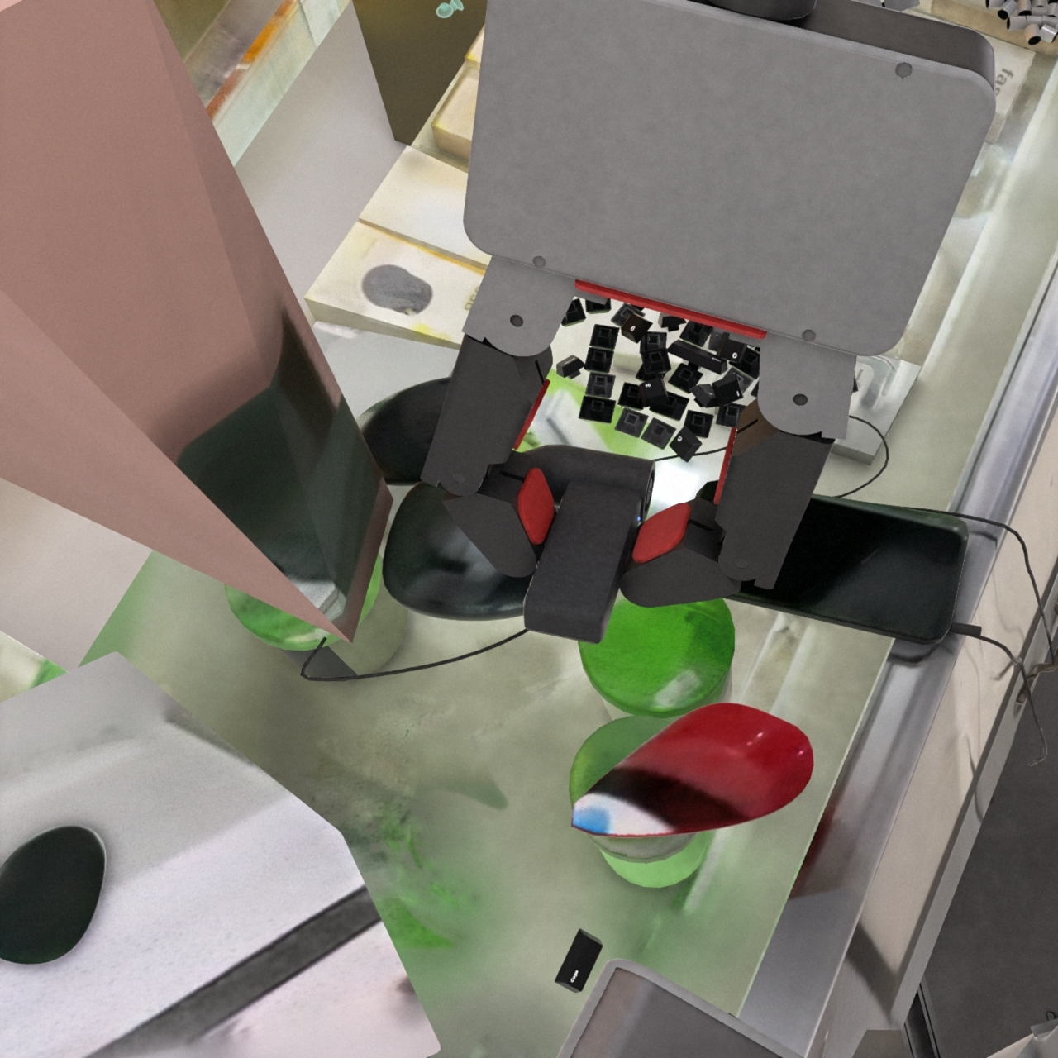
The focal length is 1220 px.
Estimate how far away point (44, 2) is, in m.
0.411
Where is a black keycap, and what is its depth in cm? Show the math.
Location: (577, 966)
Opposite edges: (567, 988), (592, 934)
Size in the image = √((592 − 567)² + (988 − 934)²) = 60 px
True size ≈ 3.2 cm
Depth = focal length × true size / size in the image = 1220 × 3.2 / 60 = 65.1 cm
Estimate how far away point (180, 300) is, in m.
0.526
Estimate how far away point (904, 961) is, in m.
0.862
